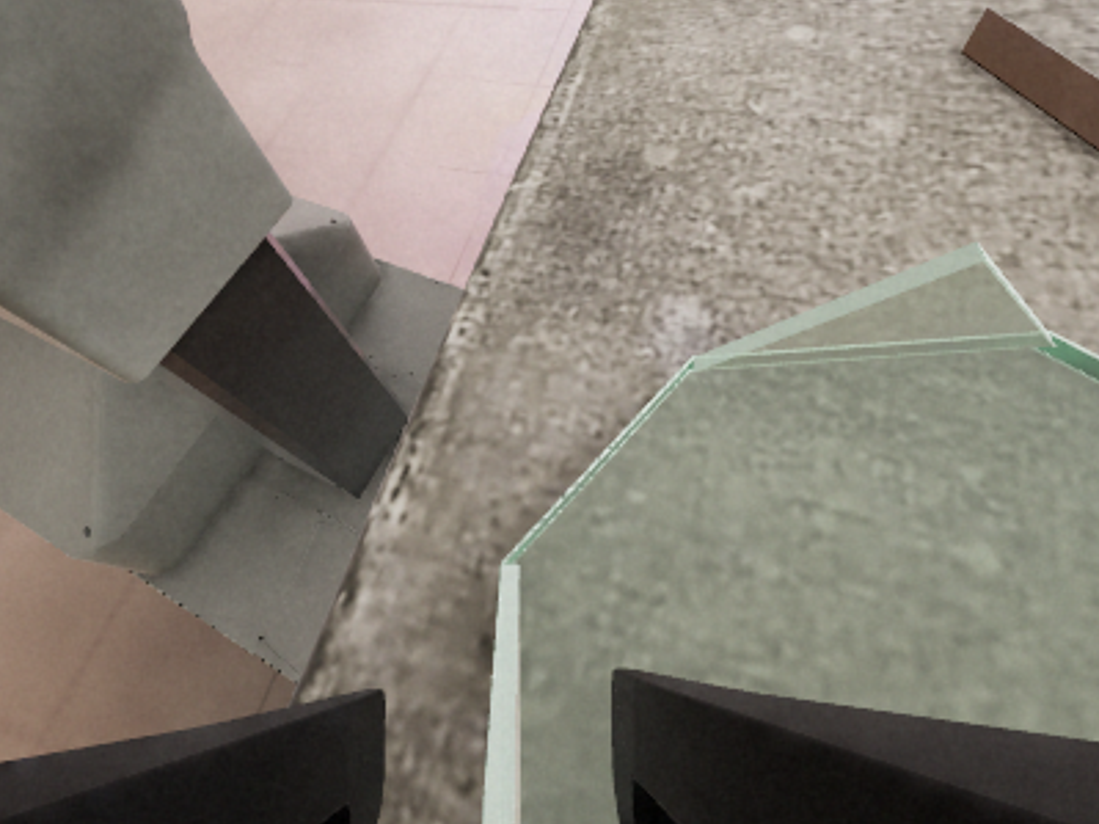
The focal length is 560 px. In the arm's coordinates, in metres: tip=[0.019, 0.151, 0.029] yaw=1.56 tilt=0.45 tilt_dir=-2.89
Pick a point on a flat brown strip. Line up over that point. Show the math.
Flat brown strip: at (1023, 64)
Going straight down, the gripper lands at: (511, 724)
Error right in the image ≈ 0.127 m
Error up in the image ≈ 0.141 m
Image right, in the arm's axes = (cos(yaw), sin(yaw)) = (cos(1.56), sin(1.56)) = (0.011, 1.000)
Image up, in the arm's axes = (-sin(yaw), cos(yaw)) = (-1.000, 0.011)
Move = error right × image right + error up × image up = 0.127 × (0.011, 1.000) + 0.141 × (-1.000, 0.011) = (-0.140, 0.129) m
Target = tip + move = (0.019, 0.151) + (-0.140, 0.129) = (-0.121, 0.280) m
Distance to move = √((-0.140)² + 0.129²) = 0.190 m
Lined up before the move (within 0.02 m)? 0.190 ≥ 0.02, so no
